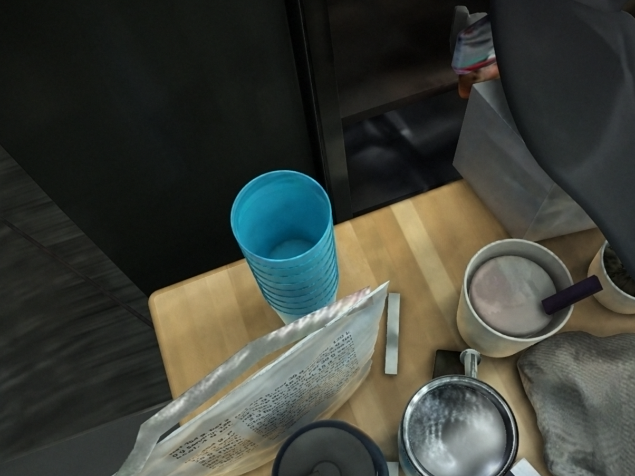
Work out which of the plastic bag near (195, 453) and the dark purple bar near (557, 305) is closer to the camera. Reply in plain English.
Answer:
The plastic bag sits closer.
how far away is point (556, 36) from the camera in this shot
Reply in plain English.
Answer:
Point (556, 36) sits about 0.57 metres away.
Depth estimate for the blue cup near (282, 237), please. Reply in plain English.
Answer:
I'd say 0.57 metres.
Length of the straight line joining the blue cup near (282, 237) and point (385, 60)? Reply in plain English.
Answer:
roughly 0.65 metres
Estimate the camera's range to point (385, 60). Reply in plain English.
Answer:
Estimated at 1.11 metres.
